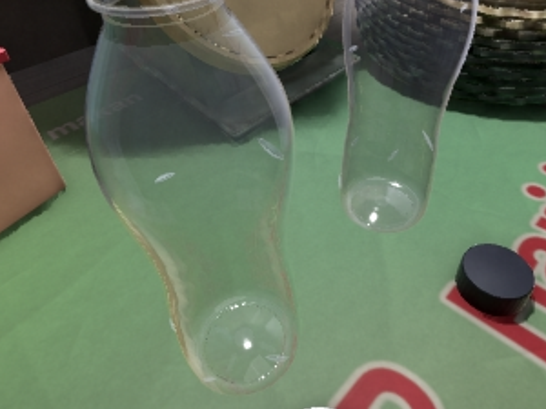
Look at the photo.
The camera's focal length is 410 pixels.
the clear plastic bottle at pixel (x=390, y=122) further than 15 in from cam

no

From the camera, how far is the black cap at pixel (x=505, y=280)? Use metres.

about 0.230 m

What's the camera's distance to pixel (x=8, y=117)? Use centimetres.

about 28.6 cm

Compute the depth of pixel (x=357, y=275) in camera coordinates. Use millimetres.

about 262 mm

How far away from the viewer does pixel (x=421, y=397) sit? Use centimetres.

about 20.9 cm

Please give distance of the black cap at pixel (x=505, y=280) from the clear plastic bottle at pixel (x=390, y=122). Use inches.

about 4.4 in

